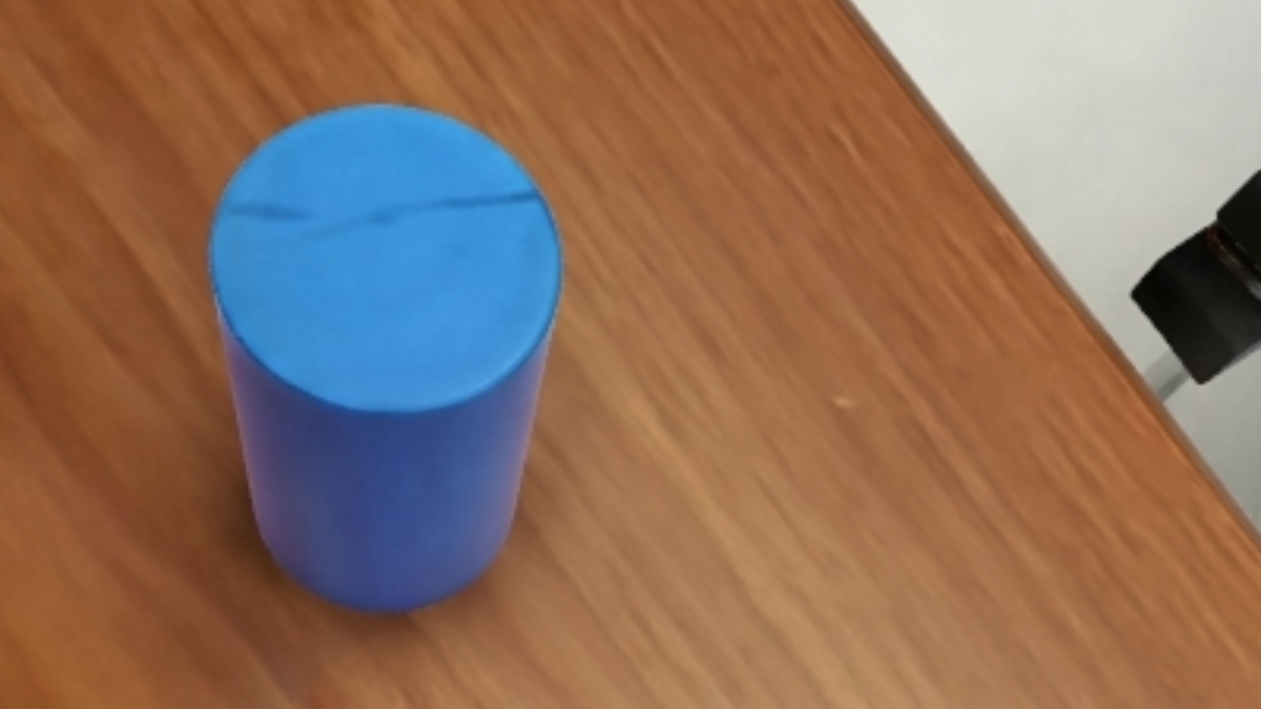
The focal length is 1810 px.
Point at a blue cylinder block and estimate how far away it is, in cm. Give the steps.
Location: (323, 297)
Opposite edges: (230, 385), (554, 326)
Apparent span = √((554 - 230)² + (385 - 326)²) = 329 px
Real span ≈ 3.0 cm
Depth = focal length · real span / apparent span = 1810 · 3.0 / 329 = 16.5 cm
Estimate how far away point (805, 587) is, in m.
0.221
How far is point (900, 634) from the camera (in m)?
0.222
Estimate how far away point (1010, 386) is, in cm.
23.8
